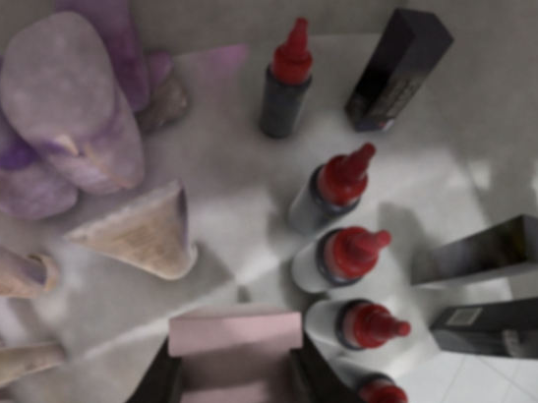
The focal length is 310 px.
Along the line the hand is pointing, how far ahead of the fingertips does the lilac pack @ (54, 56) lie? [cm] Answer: 5.3 centimeters
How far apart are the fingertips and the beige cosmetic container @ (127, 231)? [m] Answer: 0.048 meters
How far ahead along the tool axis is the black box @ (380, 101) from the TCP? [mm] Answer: 135 millimeters
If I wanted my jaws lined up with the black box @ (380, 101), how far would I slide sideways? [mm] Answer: right 107 millimeters
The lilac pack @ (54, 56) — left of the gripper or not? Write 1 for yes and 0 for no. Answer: 1
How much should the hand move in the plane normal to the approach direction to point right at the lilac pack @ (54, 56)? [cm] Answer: left 6.6 centimeters, then up 8.3 centimeters
